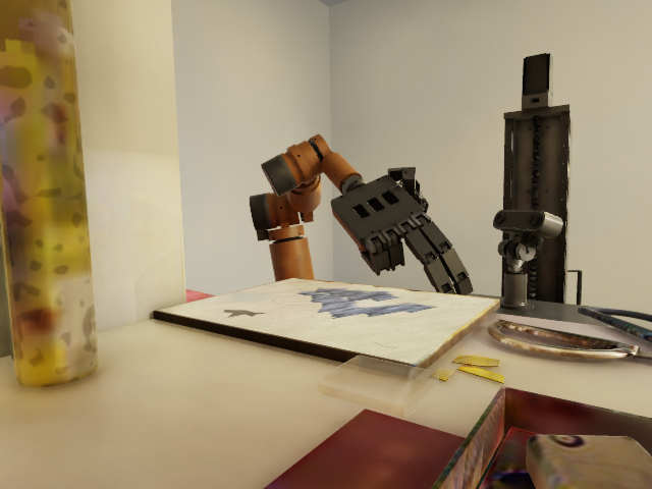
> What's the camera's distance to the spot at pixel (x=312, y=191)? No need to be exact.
about 98 centimeters
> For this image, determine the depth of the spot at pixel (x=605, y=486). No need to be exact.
about 12 centimeters
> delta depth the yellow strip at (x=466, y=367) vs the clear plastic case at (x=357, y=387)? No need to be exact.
about 5 centimeters
